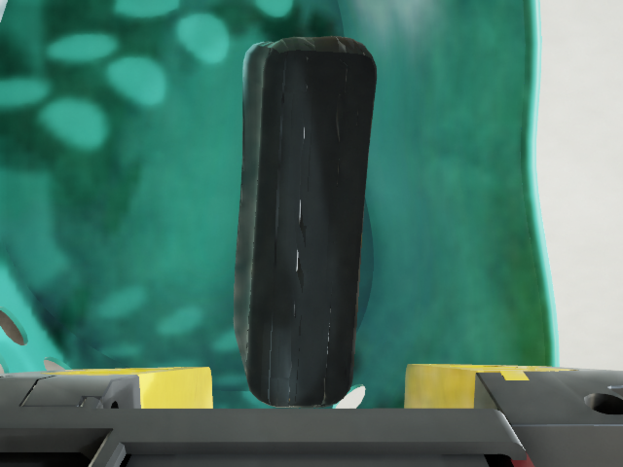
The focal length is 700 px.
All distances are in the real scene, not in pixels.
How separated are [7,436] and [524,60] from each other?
0.113 m

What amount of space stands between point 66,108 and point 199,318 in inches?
3.31

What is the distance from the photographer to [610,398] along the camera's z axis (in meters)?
0.100

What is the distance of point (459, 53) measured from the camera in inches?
6.43

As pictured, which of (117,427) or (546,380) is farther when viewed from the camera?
(546,380)

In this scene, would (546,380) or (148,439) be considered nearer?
(148,439)

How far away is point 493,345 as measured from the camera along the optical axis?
0.598 ft

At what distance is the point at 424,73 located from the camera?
18.2 cm

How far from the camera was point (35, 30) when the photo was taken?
0.213 meters

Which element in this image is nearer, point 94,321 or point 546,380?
point 546,380

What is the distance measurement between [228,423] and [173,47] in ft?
0.542

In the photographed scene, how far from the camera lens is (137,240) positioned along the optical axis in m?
0.237

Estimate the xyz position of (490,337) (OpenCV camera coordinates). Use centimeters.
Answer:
(4.7, 2.7, 18.3)

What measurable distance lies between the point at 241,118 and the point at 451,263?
86mm

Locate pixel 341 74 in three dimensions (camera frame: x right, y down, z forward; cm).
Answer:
(0.7, -3.9, 17.3)

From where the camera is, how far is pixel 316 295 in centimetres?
18.7

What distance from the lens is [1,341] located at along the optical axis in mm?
206

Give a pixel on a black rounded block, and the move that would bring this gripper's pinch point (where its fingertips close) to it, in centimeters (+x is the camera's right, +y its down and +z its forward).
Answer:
(277, 240), offset (-0.8, -3.8, 1.1)
